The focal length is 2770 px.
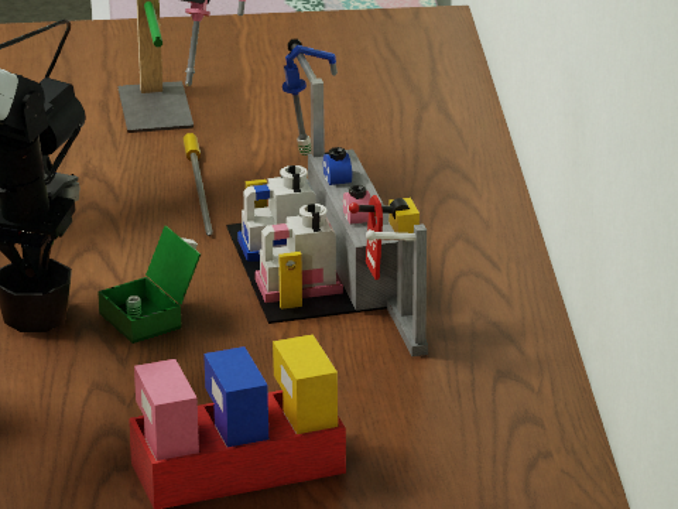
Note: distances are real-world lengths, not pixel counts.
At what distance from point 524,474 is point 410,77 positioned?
3.327 feet

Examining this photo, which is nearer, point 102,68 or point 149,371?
point 149,371

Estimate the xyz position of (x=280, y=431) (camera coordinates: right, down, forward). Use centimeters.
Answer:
(-6.3, 19.1, 298.6)

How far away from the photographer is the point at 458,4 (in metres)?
4.27

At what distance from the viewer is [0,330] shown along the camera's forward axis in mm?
3295

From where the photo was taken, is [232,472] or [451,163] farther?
[451,163]

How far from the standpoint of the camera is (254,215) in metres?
3.44

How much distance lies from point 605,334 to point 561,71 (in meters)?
0.38

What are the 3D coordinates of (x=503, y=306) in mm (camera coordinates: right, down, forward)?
(198, 62, 3338)

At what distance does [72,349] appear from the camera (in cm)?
325.5

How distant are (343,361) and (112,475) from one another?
1.137 feet

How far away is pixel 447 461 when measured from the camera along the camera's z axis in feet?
9.98

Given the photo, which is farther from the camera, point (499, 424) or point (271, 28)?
point (271, 28)

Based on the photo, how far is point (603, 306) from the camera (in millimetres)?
3078

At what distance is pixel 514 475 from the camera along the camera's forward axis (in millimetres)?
3016

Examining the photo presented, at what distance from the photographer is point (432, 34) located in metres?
4.03

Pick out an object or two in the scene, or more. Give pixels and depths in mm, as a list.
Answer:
- yellow box (300,364): 2978 mm
- crate (218,465): 2962 mm
- blue box (233,412): 2944 mm
- grey stand (401,229): 3220 mm

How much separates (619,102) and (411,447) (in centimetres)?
45.5
